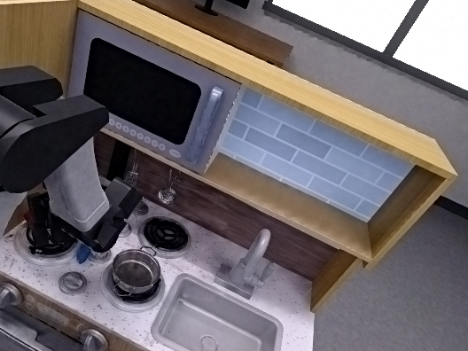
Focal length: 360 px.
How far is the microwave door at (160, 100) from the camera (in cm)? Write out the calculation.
True size ≈ 30.9 cm
Opposite edges: (72, 59), (222, 129)
Size in the image = √((222 - 72)² + (129 - 59)²) = 166 px
Distance from the camera = focal length × true size / size in the image = 360 × 30.9 / 166 = 67.0 cm
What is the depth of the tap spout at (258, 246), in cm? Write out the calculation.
True size ≈ 10.1 cm
Opposite edges: (243, 274), (268, 230)
Size in the image = √((268 - 243)² + (274 - 230)²) = 51 px
Distance from the camera = focal length × true size / size in the image = 360 × 10.1 / 51 = 71.3 cm
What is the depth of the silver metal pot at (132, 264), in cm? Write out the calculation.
True size ≈ 10.1 cm
Opposite edges: (113, 276), (159, 264)
Size in the image = √((159 - 113)² + (276 - 264)²) = 48 px
Distance from the camera = focal length × true size / size in the image = 360 × 10.1 / 48 = 75.8 cm
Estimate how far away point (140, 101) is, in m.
0.675
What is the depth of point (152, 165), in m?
0.917
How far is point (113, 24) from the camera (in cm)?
61.4
